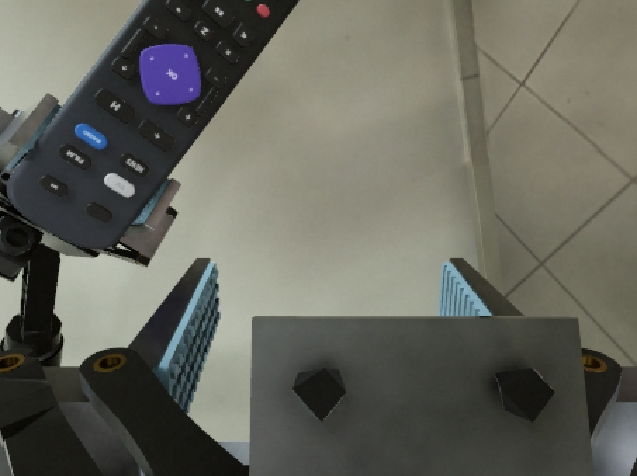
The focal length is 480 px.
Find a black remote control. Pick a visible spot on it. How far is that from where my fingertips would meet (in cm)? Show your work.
Where the fingertips would meet: pixel (328, 281), depth: about 17.3 cm
Black remote control: pixel (144, 66), depth: about 18.8 cm
Forward = object depth - fingertip depth = 18.8 - 17.3 = 1.5 cm
Right of the fingertips: about -7.1 cm
Down from the fingertips: about -8.1 cm
Straight-line distance = sqrt(forward^2 + right^2 + down^2) = sqrt(1.5^2 + (-7.1)^2 + (-8.1)^2) = 10.9 cm
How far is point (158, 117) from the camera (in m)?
0.20
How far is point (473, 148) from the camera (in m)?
1.26
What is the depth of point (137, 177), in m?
0.20
